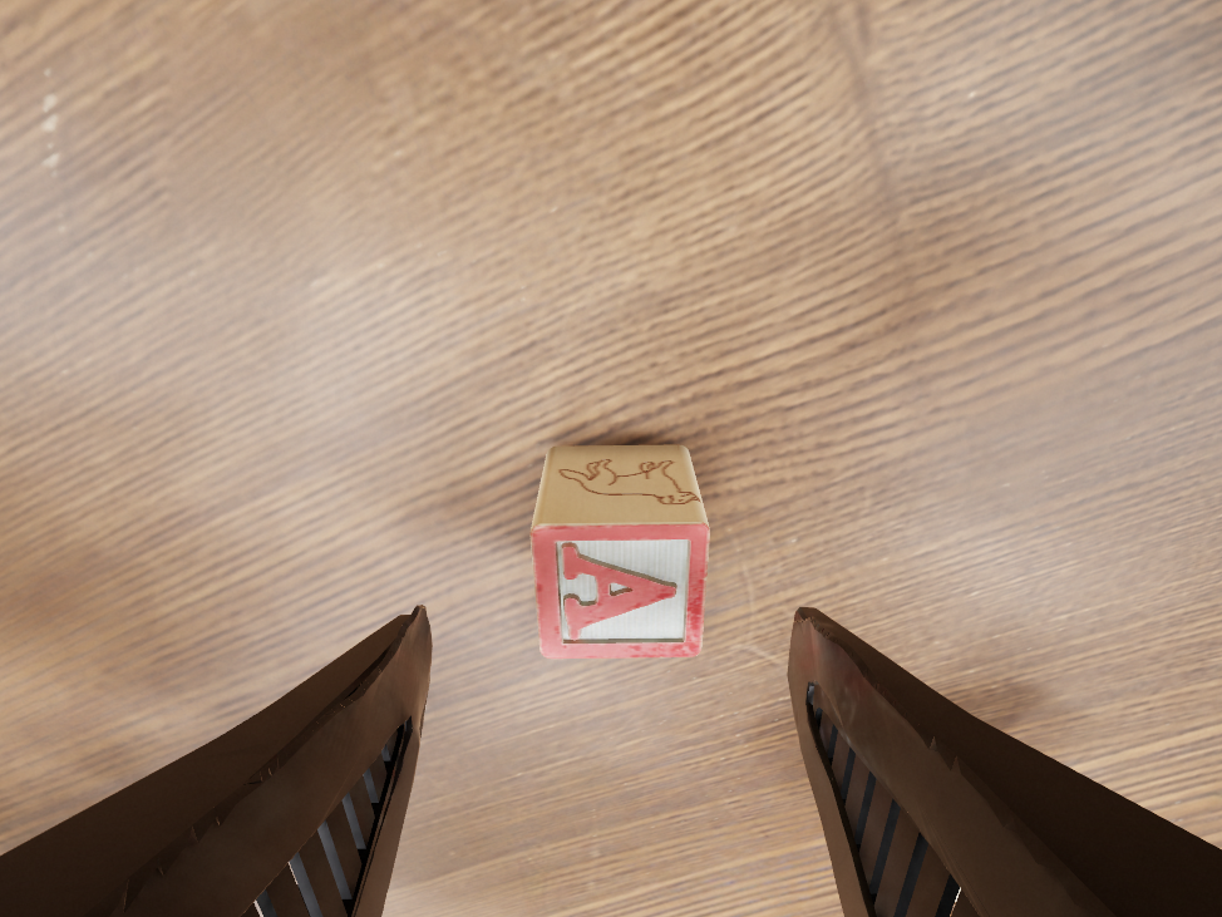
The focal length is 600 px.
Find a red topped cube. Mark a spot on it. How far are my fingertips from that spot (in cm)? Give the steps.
Where the fingertips would meet: at (607, 640), depth ~ 9.7 cm
Red topped cube: at (637, 588), depth ~ 10.4 cm
Forward = object depth - fingertip depth = 10.4 - 9.7 = 0.7 cm
Right of the fingertips ~ 0.5 cm
Down from the fingertips ~ -0.6 cm
Total distance = sqrt(forward**2 + right**2 + down**2) = sqrt(0.7**2 + 0.5**2 + (-0.6)**2) = 1.0 cm
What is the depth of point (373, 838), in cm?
7.7
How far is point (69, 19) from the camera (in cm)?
9.3
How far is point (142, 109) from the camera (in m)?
0.099
